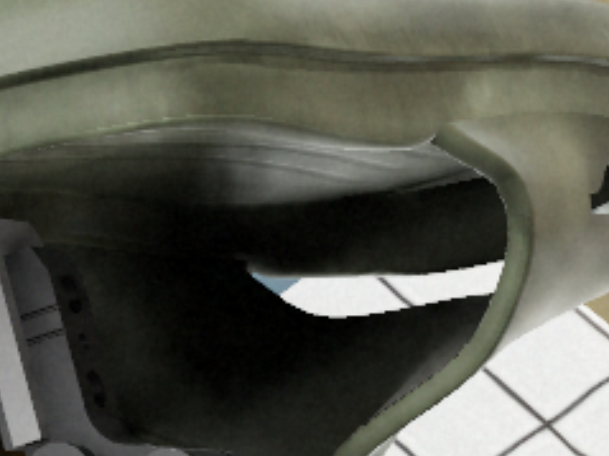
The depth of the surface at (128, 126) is 63.8 centimeters.
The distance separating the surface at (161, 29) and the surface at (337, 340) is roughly 19.6 centimeters.
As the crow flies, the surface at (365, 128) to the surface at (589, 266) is 11.0 centimeters.
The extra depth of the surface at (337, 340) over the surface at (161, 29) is 18.9 centimeters.
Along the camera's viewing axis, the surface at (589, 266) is 78.3 centimeters out.
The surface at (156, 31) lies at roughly 63.6 centimeters from the camera.
